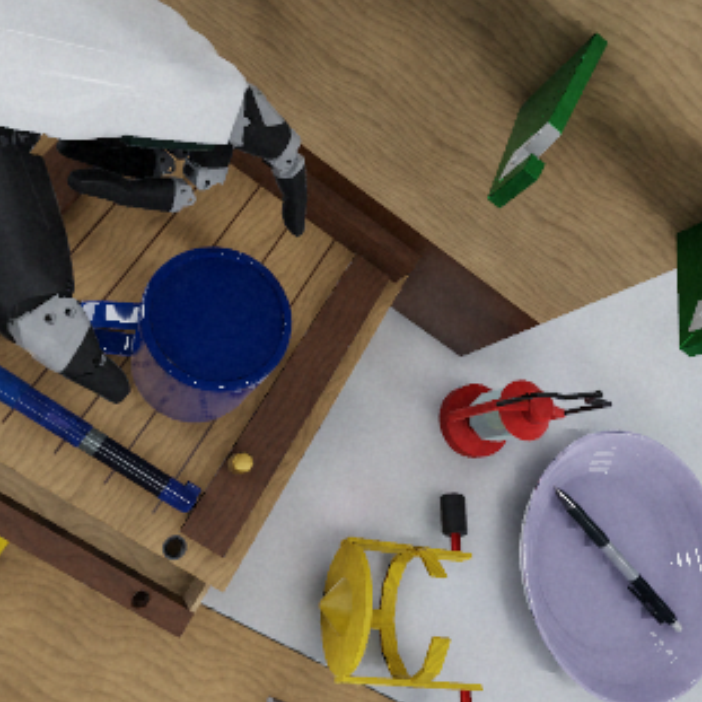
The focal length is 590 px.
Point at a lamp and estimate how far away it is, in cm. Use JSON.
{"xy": [479, 416], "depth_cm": 41.7}
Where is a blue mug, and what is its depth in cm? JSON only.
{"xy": [192, 323], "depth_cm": 25.2}
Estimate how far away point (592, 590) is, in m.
0.46
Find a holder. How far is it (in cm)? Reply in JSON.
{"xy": [348, 567], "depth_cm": 35.7}
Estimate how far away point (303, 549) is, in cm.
39.3
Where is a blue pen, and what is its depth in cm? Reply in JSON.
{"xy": [16, 387], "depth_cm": 29.6}
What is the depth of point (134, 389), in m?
0.33
